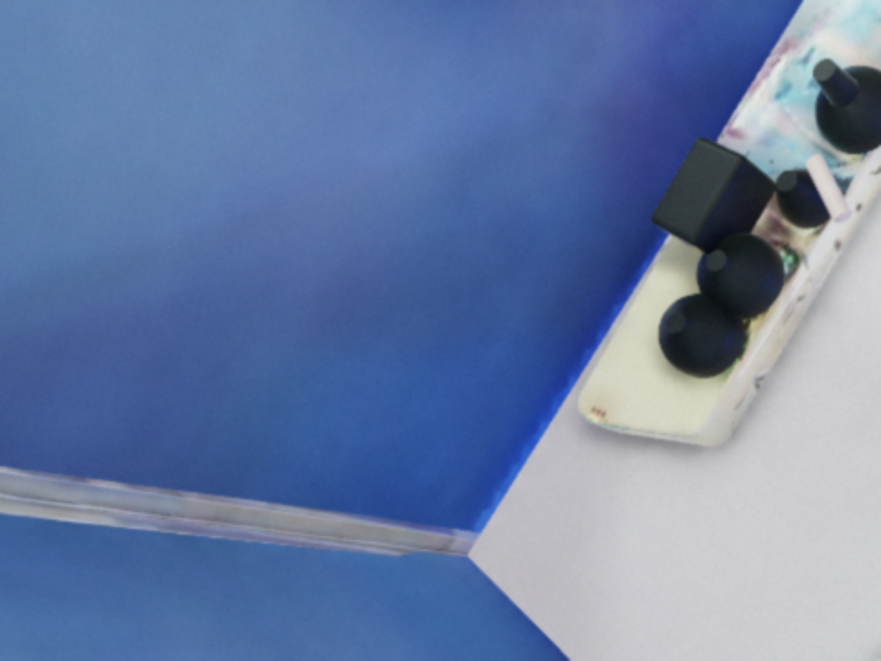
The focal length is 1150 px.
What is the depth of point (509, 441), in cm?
67.1
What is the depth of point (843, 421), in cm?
55.0
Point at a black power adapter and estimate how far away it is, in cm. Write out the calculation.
Location: (705, 197)
Endpoints: (664, 194), (781, 288)
Apparent span = sqrt((781 - 664)^2 + (288 - 194)^2) = 150 px
Actual span ≈ 7.1 cm
Distance = focal length * actual span / apparent span = 1150 * 7.1 / 150 = 54.4 cm
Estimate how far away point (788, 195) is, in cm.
52.5
